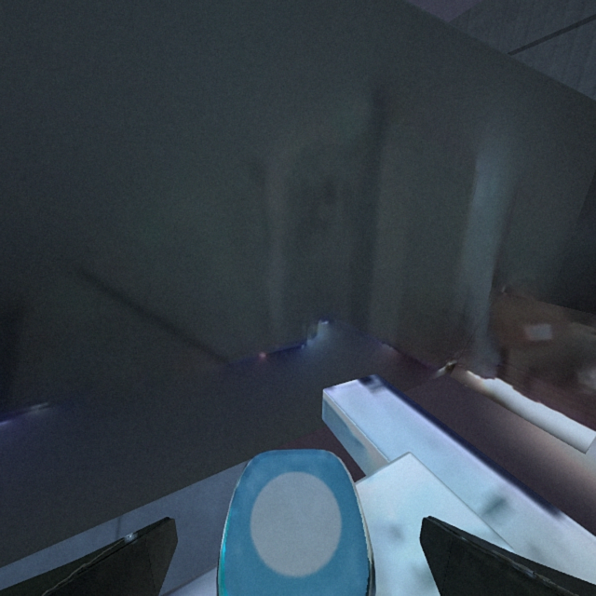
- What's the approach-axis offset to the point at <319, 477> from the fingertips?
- Approx. 4.5 centimetres.
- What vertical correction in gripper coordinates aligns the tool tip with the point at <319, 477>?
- 3.5 centimetres down.
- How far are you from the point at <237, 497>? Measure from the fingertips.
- Approx. 6.1 centimetres.
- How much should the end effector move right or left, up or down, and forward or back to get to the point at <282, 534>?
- 0.7 centimetres left, 3.8 centimetres down and 1.9 centimetres forward.
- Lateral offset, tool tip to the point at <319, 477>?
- 1.2 centimetres right.
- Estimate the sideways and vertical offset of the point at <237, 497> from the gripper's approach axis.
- 3.2 centimetres left and 3.8 centimetres down.
